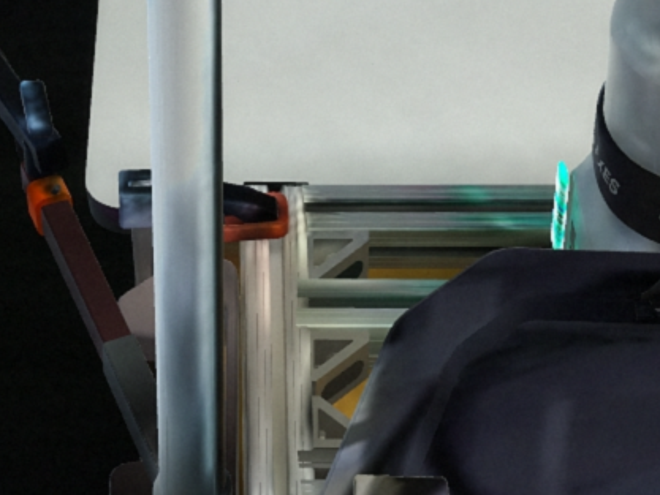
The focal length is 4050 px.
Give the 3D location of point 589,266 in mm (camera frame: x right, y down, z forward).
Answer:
(135, 10, 2103)

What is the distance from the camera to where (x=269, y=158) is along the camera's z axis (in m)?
2.46

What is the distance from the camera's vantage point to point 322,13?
2.54 meters

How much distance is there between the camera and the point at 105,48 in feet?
8.27

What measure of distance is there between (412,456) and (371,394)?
0.04 meters

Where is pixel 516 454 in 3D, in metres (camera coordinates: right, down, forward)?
(0.094, 0.104, 2.035)

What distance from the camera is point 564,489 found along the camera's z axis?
2020 mm

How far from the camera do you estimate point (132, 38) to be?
2.53 m

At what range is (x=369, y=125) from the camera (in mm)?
2478

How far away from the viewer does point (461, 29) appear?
2.54 metres

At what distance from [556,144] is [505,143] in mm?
31

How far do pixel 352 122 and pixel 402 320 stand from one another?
1.382 feet

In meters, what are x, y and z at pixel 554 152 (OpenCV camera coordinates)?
(0.137, -0.058, 2.464)

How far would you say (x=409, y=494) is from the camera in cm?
197.2

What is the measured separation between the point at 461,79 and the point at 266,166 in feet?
0.46

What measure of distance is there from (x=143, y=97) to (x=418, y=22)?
7.20 inches

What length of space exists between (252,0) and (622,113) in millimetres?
426

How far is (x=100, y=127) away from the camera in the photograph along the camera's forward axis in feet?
8.12
